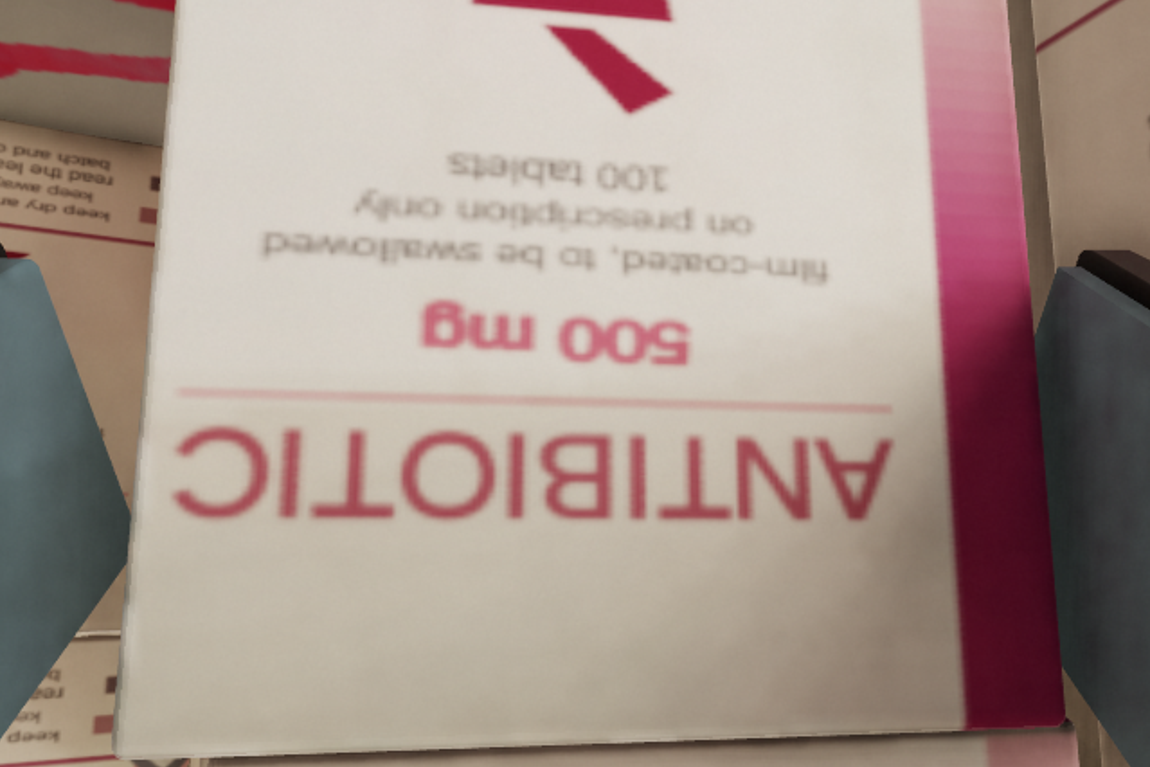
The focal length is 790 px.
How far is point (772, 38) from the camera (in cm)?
6.6
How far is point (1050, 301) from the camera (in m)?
0.067
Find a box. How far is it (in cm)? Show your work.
Position in the image: (495, 231)
Edge pixels: (149, 311), (1029, 280)
Span in pixels = √((1029 - 149)² + (311 - 280)²) = 881 px
Real span ≈ 6.8 cm
Distance from the camera = focal length × real span / span in pixels = 790 × 6.8 / 881 = 6.1 cm
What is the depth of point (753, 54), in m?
0.065
